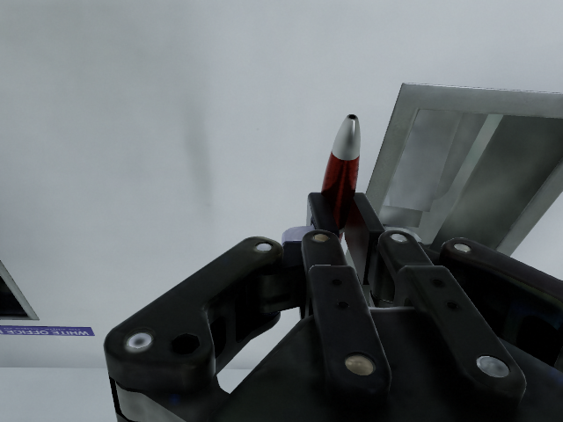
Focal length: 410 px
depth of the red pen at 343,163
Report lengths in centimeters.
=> 15.0 centimetres
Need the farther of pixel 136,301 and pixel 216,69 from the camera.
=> Pixel 136,301
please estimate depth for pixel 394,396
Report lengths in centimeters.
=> 7.9 centimetres
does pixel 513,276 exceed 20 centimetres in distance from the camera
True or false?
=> False
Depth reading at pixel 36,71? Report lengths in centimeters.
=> 25.6 centimetres
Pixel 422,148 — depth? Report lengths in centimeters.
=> 51.0 centimetres
